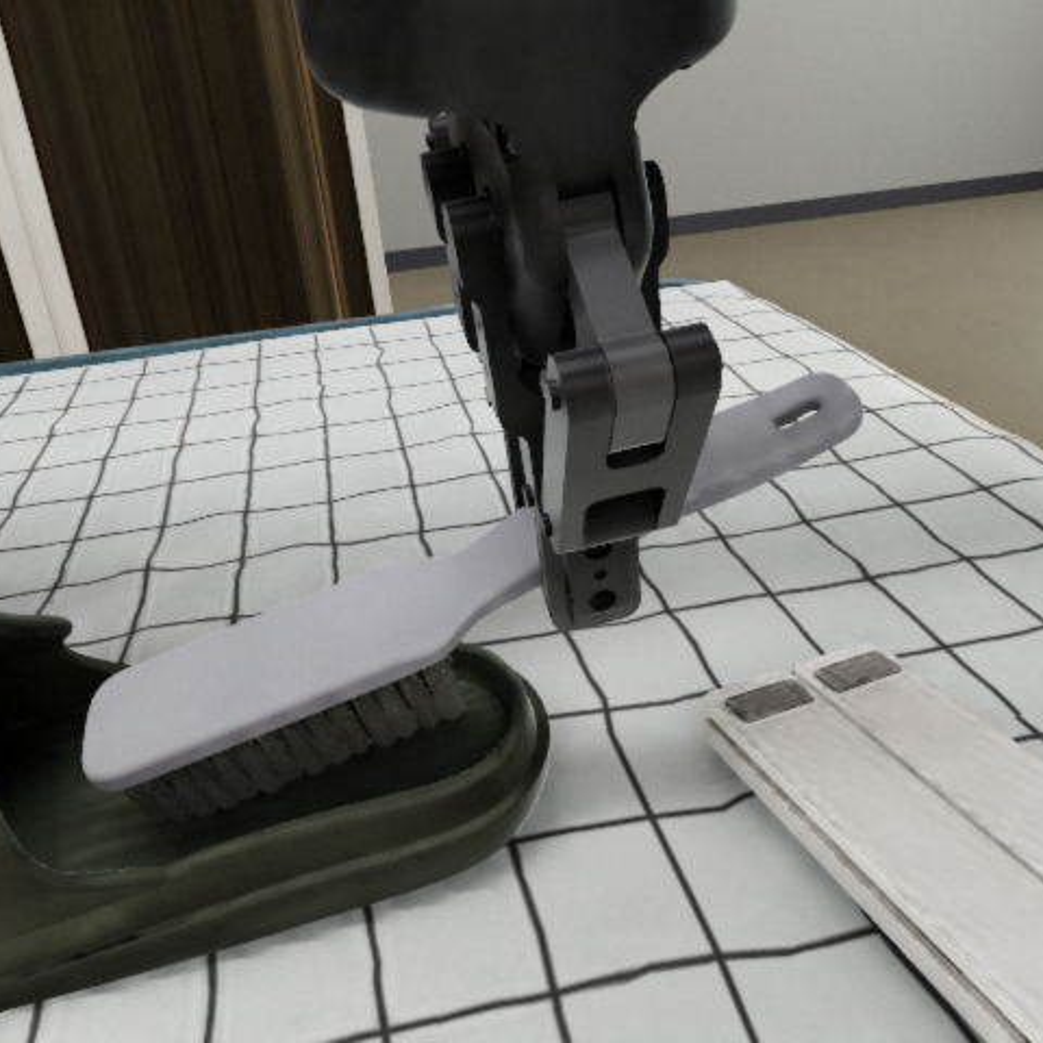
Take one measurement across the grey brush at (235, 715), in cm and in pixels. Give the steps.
Physical size ≈ 10.5 cm
Endpoints: (87, 776), (492, 611)
Apparent size = √((492 − 87)² + (776 − 611)²) = 437 px
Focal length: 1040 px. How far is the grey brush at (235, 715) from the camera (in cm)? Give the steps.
Distance = focal length × physical size ÷ apparent size = 1040 × 10.5 ÷ 437 = 25.0 cm
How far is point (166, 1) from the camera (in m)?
0.900
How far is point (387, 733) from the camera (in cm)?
26.3
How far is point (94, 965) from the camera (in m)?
0.231
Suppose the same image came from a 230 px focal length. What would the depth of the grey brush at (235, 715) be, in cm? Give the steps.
Distance = focal length × physical size ÷ apparent size = 230 × 10.5 ÷ 437 = 5.5 cm
